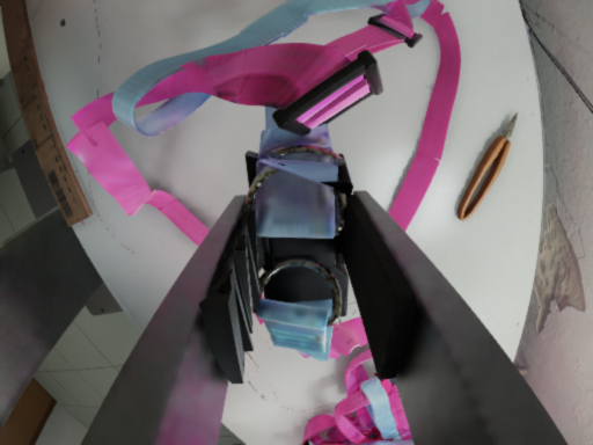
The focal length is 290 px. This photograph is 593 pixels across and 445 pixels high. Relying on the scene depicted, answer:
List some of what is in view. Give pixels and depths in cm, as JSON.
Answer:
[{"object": "wooden ruler", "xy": [59, 187], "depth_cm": 19.9}, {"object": "small orange handled scissors", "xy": [496, 153], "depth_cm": 19.1}]

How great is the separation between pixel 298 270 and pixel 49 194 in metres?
0.76

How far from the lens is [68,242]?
356 mm

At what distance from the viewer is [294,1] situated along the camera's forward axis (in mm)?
115

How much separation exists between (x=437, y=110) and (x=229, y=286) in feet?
0.65

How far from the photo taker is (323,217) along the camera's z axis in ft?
0.23

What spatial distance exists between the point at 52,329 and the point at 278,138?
41.5 cm

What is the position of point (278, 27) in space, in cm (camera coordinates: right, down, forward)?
(-0.8, -8.8, 11.1)

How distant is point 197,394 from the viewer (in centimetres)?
3.1

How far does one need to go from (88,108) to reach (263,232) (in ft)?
0.29

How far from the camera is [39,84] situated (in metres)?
0.16

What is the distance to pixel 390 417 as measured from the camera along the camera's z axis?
0.27 metres

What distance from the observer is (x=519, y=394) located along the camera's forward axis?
0.065 feet

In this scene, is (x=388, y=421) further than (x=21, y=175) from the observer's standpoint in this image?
No

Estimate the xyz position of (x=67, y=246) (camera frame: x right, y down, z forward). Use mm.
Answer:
(-349, 36, 352)

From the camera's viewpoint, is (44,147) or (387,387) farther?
(387,387)

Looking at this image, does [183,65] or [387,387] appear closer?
[183,65]

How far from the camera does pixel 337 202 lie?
7.0cm
